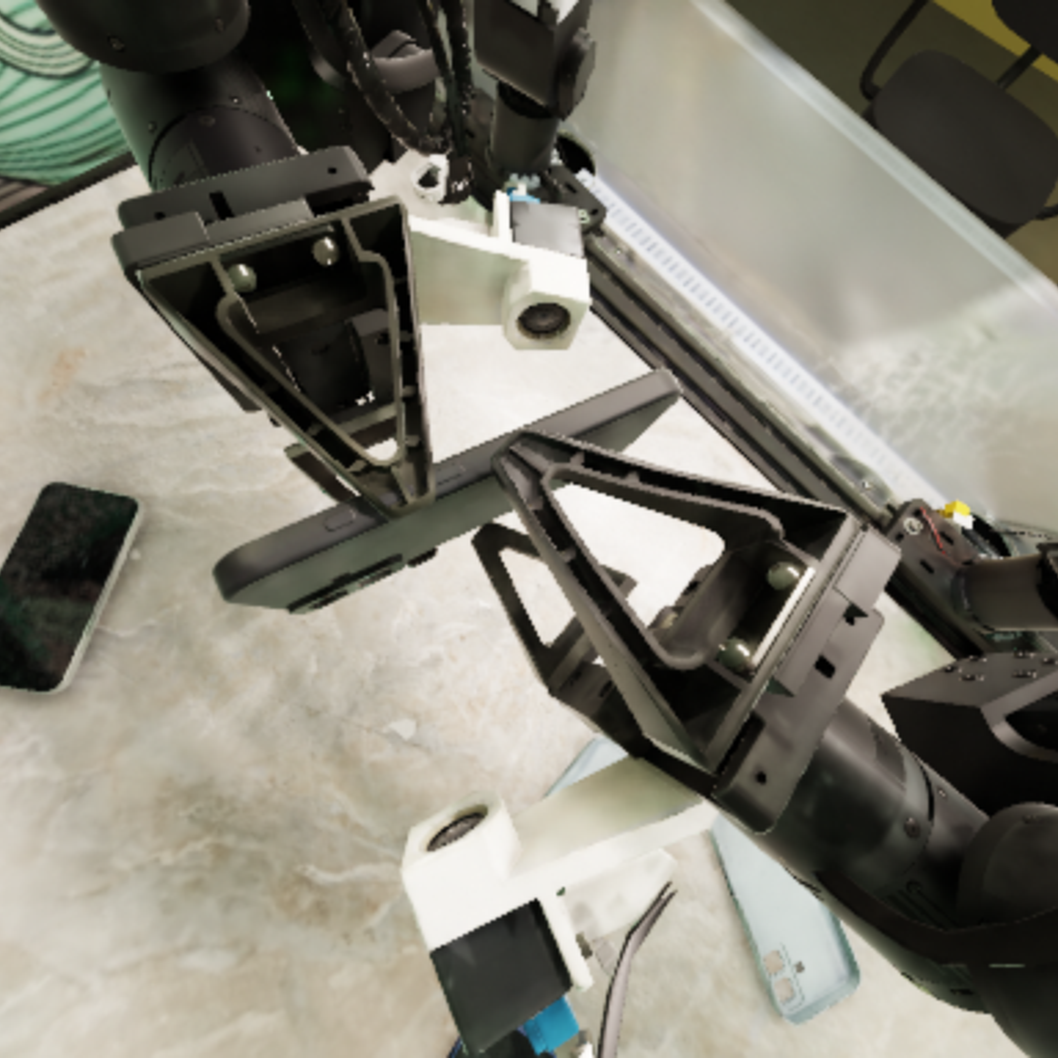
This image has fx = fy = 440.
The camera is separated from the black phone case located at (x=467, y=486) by 12 centimeters.
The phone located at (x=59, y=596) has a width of 8 centimeters.
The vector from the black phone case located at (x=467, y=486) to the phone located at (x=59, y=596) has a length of 37 centimeters.
